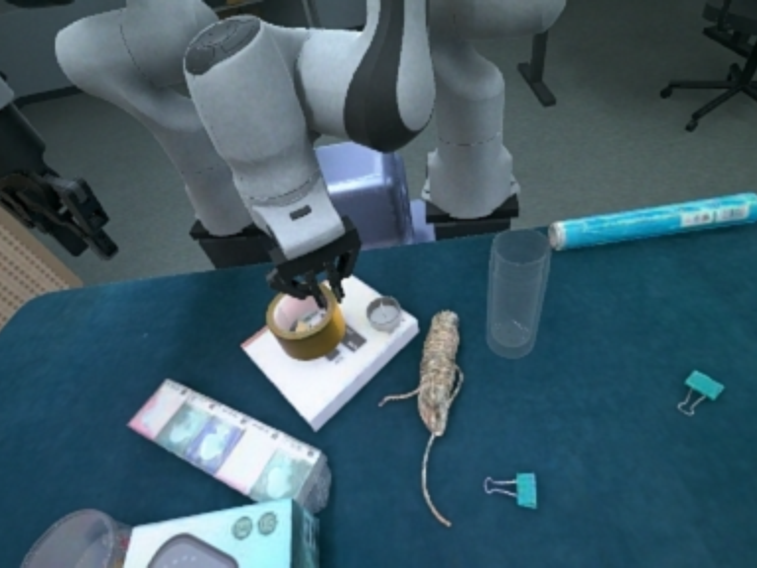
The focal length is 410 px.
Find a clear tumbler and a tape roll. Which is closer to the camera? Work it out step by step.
Clear tumbler: pixel (507, 322), depth ≈ 49.9 cm
Tape roll: pixel (332, 336), depth ≈ 56.0 cm
Comparison: 49.9 < 56.0
Closer: clear tumbler
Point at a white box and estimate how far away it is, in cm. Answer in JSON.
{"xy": [322, 383], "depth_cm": 54.8}
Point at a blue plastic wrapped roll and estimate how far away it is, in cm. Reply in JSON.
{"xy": [641, 219], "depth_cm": 63.1}
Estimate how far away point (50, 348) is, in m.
0.727
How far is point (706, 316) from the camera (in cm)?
55.1
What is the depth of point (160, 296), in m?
0.768
